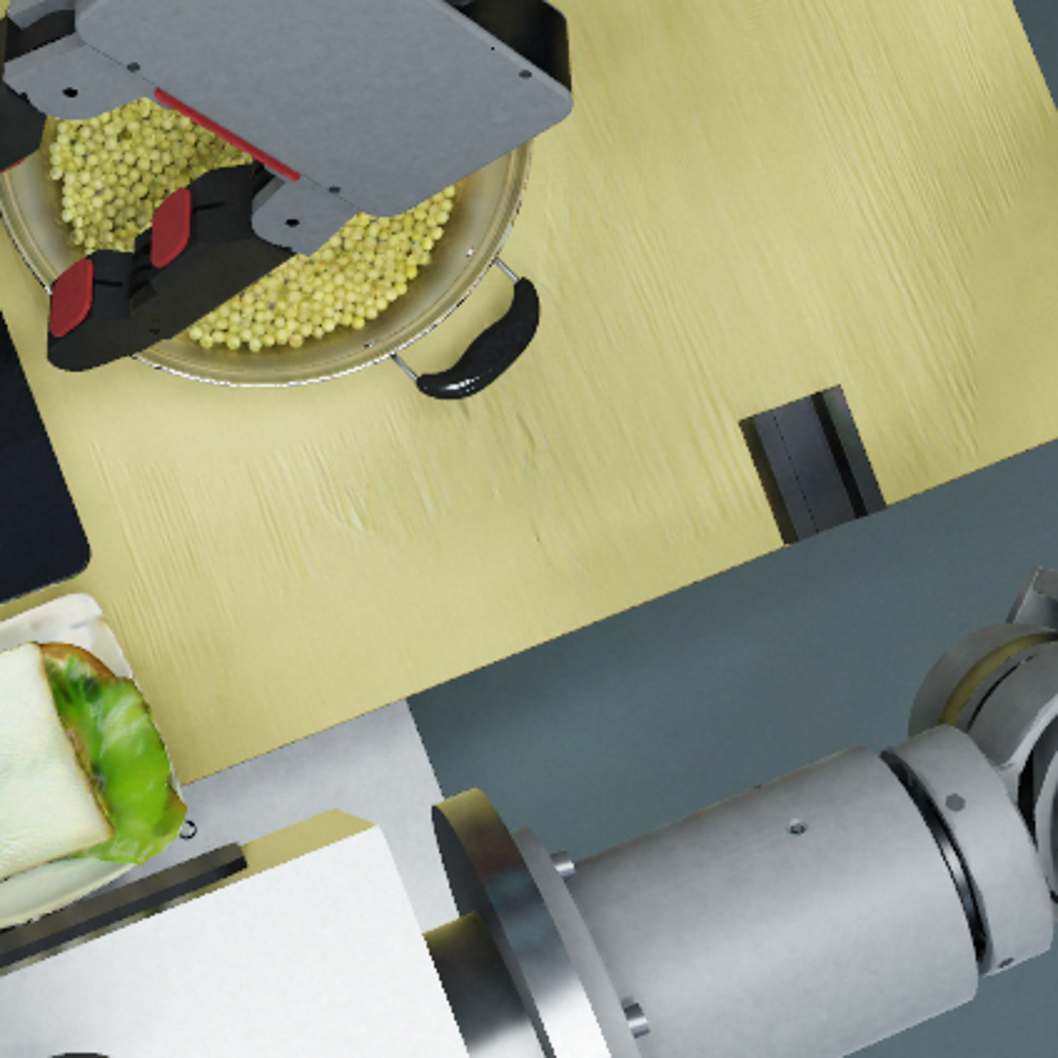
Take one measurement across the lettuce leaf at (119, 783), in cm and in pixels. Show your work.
Actual size ≈ 9.3 cm
Edge pixels: (108, 676), (128, 860)
Size in the image = √((128 - 108)² + (860 - 676)²) = 185 px
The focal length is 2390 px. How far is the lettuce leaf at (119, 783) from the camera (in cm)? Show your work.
Depth = focal length × actual size / size in the image = 2390 × 9.3 / 185 = 120.1 cm
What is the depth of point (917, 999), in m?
0.781
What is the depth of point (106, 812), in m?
1.204
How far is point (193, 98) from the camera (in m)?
0.943
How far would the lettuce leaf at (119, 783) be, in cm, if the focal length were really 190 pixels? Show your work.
Depth = focal length × actual size / size in the image = 190 × 9.3 / 185 = 9.6 cm
